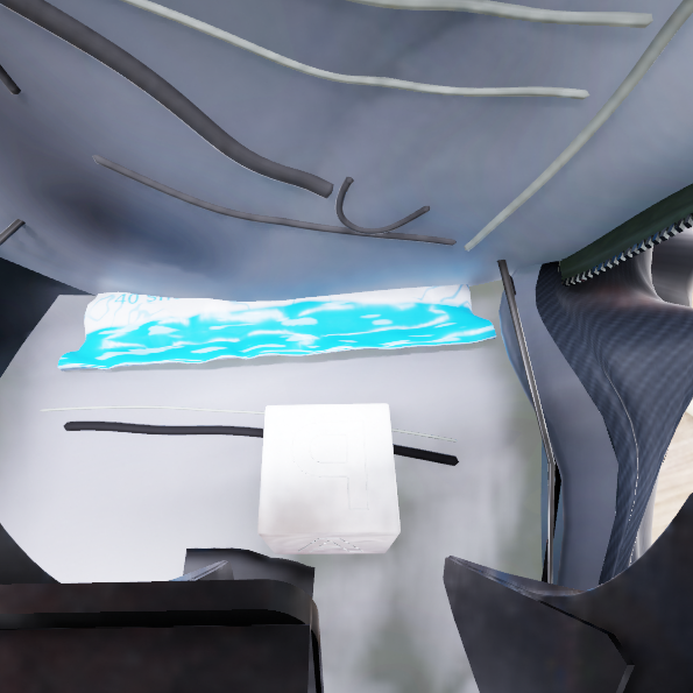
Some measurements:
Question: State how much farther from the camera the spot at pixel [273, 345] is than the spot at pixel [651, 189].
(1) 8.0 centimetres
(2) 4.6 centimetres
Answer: 1

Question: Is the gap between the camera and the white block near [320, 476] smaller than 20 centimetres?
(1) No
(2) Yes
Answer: 2

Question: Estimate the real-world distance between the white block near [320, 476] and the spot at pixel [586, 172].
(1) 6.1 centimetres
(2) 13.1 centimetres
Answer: 2

